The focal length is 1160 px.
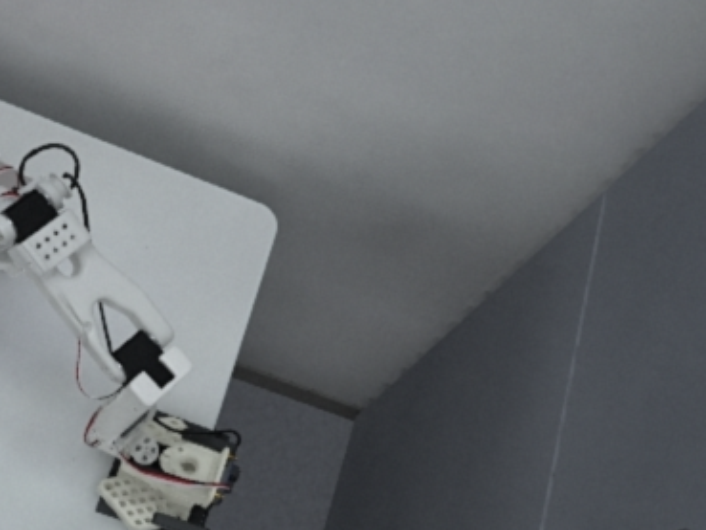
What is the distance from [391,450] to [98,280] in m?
0.775

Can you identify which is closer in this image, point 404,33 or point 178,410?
point 404,33

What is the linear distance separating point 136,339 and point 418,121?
0.413m

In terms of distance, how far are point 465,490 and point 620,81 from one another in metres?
0.453

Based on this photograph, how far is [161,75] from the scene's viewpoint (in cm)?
121.0

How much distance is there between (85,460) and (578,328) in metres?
0.476

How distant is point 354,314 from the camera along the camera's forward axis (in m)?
1.593

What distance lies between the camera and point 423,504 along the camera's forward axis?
1.334m

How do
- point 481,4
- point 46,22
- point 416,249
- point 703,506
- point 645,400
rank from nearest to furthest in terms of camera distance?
point 703,506, point 645,400, point 481,4, point 46,22, point 416,249

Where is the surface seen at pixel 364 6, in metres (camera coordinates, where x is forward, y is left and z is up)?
(1.034, -0.010, 0.231)

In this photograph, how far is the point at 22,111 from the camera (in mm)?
1207

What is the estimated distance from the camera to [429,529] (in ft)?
4.194

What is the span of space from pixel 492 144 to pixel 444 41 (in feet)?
0.509

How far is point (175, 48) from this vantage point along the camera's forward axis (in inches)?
45.79

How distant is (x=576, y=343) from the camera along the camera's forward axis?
41.96 inches

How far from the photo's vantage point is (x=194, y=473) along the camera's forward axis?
1.039 metres

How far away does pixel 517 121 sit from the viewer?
3.681 ft

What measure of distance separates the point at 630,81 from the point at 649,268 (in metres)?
0.178

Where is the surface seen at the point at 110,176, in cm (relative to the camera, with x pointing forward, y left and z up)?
(120.9, 25.3, 9.2)

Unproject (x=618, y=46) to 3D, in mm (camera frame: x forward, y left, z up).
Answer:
(994, -229, 188)

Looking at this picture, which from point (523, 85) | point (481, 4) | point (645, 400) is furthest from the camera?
point (523, 85)

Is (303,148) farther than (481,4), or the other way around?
(303,148)
